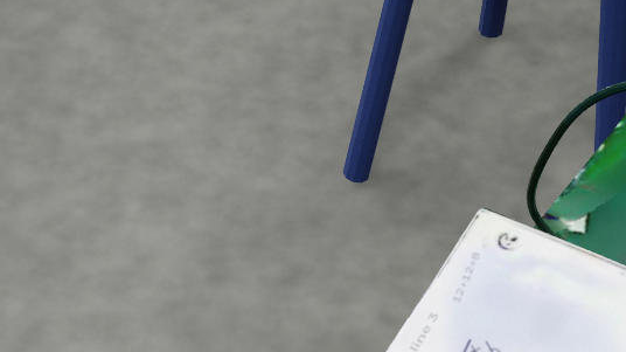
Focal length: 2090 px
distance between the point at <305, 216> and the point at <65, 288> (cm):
27
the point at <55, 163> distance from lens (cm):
230
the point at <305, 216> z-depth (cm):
224
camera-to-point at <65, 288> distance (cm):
216
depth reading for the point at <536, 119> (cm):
235
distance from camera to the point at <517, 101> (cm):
238
